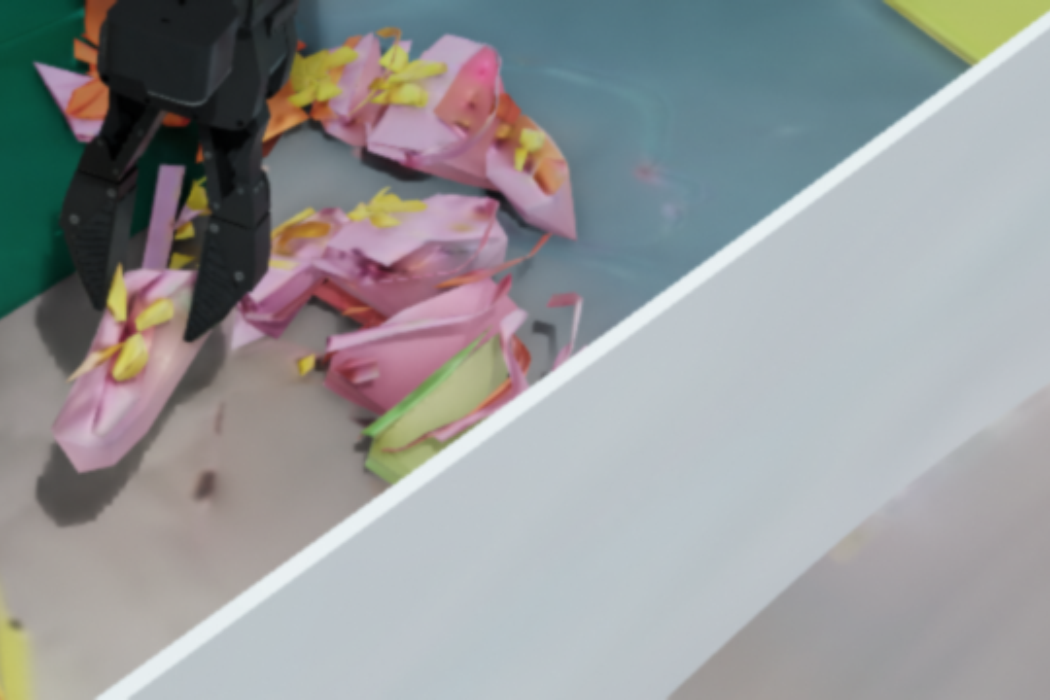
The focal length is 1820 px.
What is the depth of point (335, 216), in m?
1.162
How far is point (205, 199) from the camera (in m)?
1.181
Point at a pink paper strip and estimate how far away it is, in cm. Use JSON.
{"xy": [156, 251], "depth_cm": 115.6}
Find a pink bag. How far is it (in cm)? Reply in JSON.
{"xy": [109, 399], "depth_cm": 91.2}
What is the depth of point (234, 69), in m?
0.841
